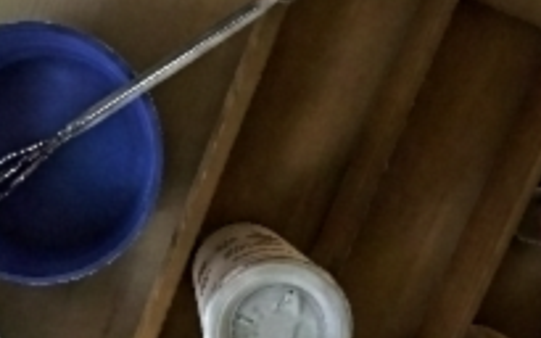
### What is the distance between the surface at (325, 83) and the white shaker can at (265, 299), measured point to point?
about 13.9 centimetres

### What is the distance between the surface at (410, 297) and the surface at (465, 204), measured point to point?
about 5.1 centimetres

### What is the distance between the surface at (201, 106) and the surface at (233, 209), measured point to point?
about 5.2 centimetres

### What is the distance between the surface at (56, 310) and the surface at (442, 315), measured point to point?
about 18.7 centimetres

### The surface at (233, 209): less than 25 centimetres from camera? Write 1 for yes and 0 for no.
0

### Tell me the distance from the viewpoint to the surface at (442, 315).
about 32.7 centimetres

